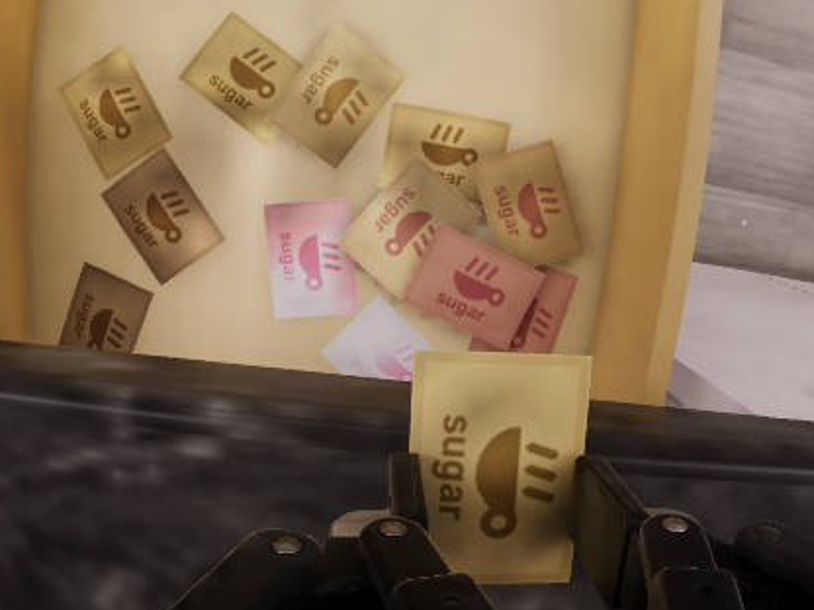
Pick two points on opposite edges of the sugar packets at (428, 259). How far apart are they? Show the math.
Physical span: about 15.9 cm
Edges: (270, 278), (582, 242)
Span in the image = sqrt((582 - 270)^2 + (278 - 242)^2) = 314 px
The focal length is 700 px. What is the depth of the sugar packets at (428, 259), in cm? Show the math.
Distance = focal length * physical span / span in the image = 700 * 15.9 / 314 = 35.4 cm
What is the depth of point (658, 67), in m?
0.276
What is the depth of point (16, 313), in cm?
34.5
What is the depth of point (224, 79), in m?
0.316
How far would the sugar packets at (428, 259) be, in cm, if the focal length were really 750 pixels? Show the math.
Distance = focal length * physical span / span in the image = 750 * 15.9 / 314 = 38.0 cm
